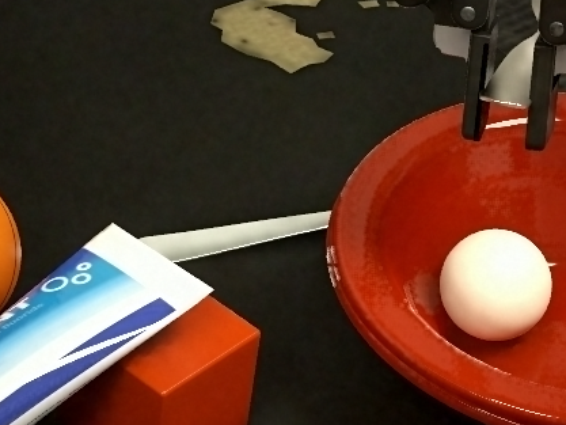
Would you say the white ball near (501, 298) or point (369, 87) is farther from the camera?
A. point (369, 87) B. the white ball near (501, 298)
A. point (369, 87)
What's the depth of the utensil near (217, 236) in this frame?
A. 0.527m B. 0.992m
B. 0.992m
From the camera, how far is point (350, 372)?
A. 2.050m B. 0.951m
B. 0.951m
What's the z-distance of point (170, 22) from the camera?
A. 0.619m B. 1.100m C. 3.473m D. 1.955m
B. 1.100m
